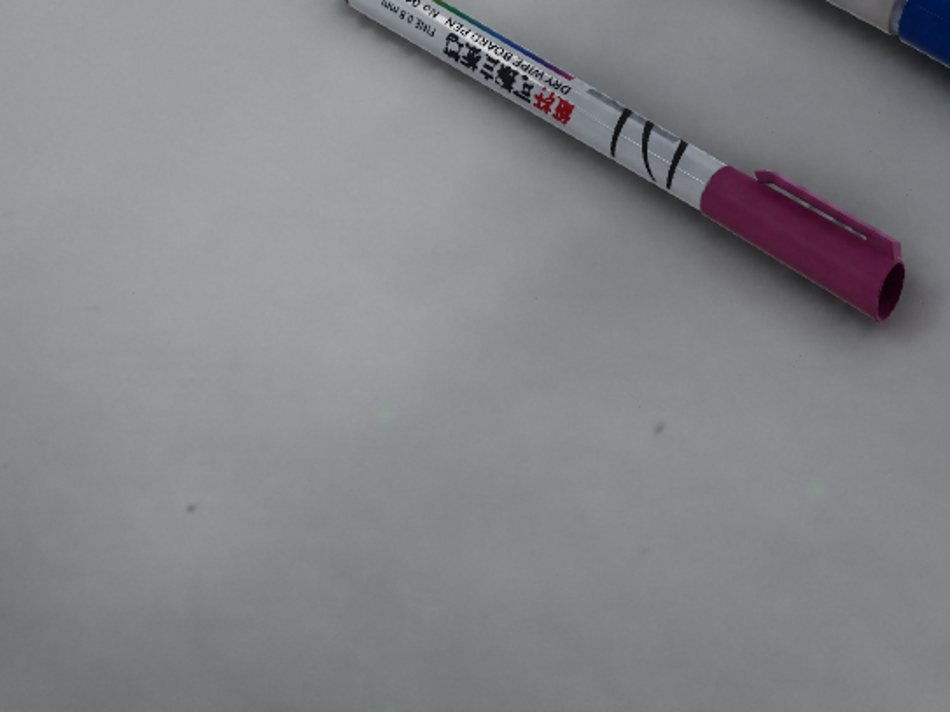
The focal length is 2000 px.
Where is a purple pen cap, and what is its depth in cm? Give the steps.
Location: (877, 263)
Endpoints: (713, 176), (902, 289)
Size in pixels = √((902 − 713)² + (289 − 176)²) = 220 px
Physical size ≈ 4.2 cm
Depth = focal length × physical size / size in pixels = 2000 × 4.2 / 220 = 38.2 cm
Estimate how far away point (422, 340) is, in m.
0.374
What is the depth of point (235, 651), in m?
0.332
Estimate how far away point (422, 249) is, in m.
0.388
